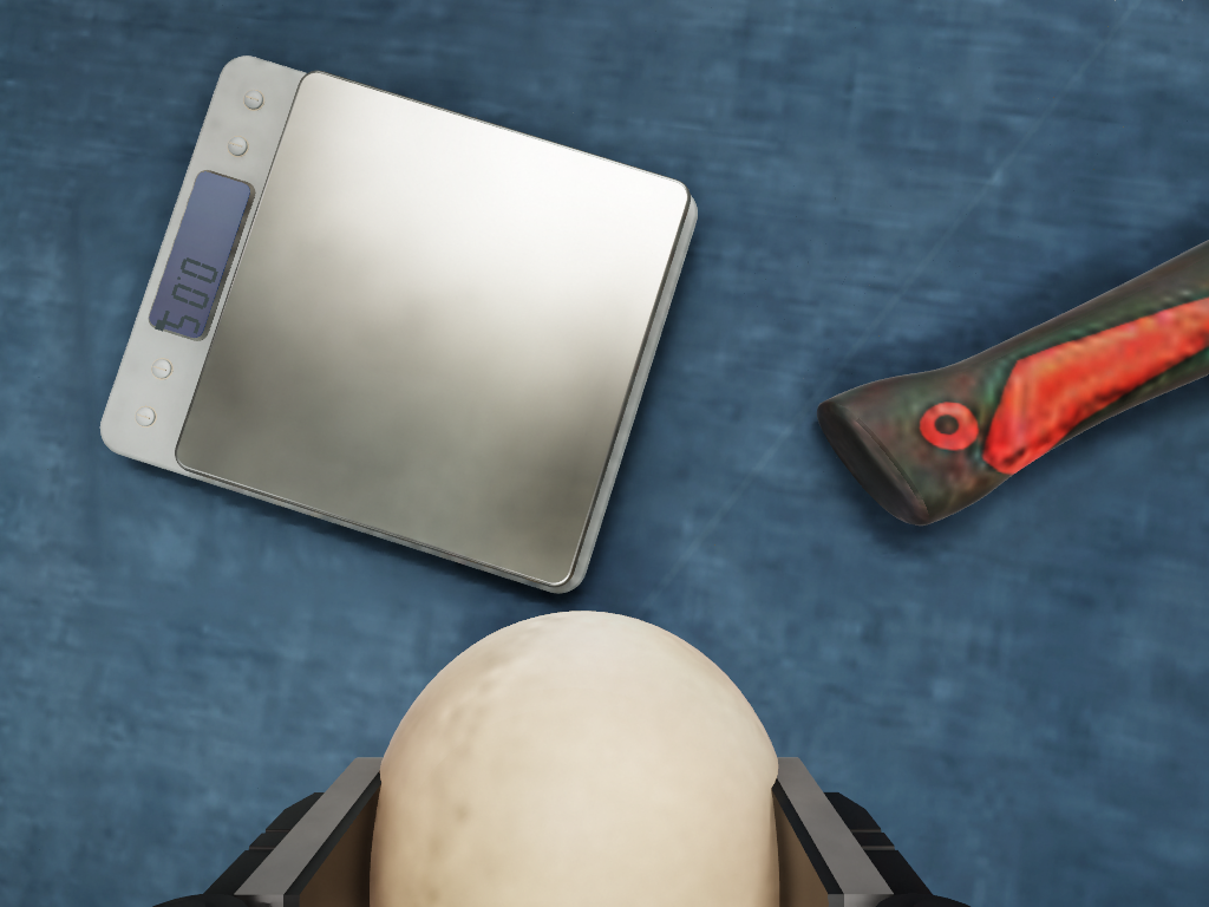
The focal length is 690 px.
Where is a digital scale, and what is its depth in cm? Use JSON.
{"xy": [478, 352], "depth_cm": 16.1}
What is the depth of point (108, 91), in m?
0.181
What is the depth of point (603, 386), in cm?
16.0
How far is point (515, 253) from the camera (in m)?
0.162
